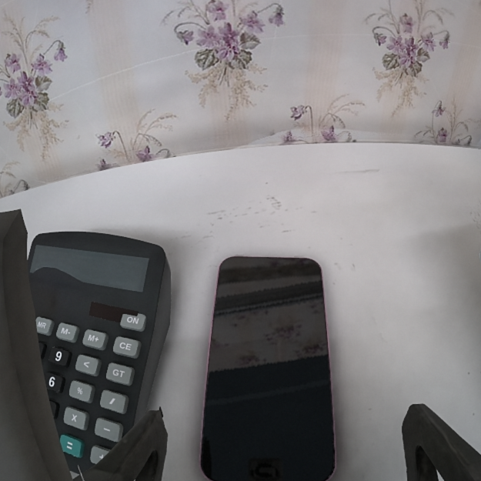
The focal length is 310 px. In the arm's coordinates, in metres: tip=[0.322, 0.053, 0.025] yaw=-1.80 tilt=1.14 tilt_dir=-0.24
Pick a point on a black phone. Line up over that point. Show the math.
Black phone: at (252, 361)
Going straight down, the gripper lands at: (276, 435)
Error right in the image ~ -0.014 m
Error up in the image ~ 0.042 m
Image right, in the arm's axes = (cos(yaw), sin(yaw)) = (cos(-1.80), sin(-1.80)) = (-0.227, -0.974)
Image up, in the arm's axes = (-sin(yaw), cos(yaw)) = (0.974, -0.227)
Move = error right * image right + error up * image up = -0.014 * (-0.227, -0.974) + 0.042 * (0.974, -0.227) = (0.044, 0.004) m
Target = tip + move = (0.322, 0.053) + (0.044, 0.004) = (0.366, 0.057) m
Length of the move = sqrt(0.044**2 + 0.004**2) = 0.044 m
Lined up before moving (within 0.02 m)? 0.044 >= 0.02, so no
